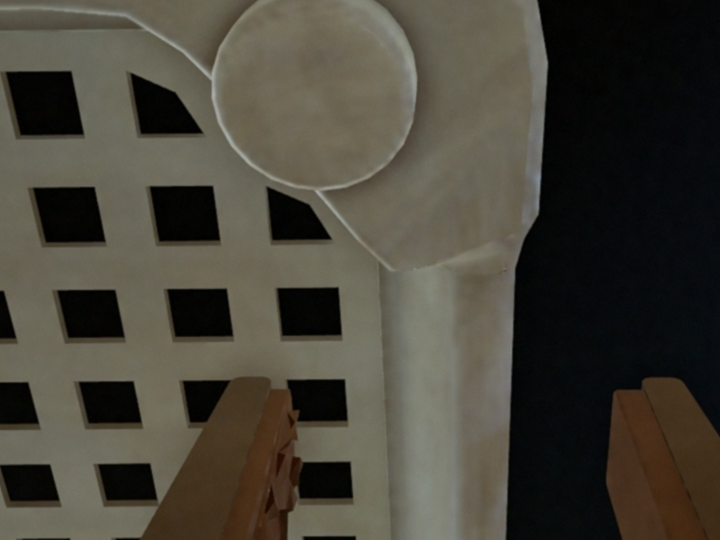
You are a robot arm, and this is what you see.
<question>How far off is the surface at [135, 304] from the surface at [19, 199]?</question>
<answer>0.7 in</answer>
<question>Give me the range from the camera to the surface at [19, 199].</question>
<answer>4.3 in</answer>
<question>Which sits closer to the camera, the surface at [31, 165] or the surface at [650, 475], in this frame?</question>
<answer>The surface at [650, 475]</answer>
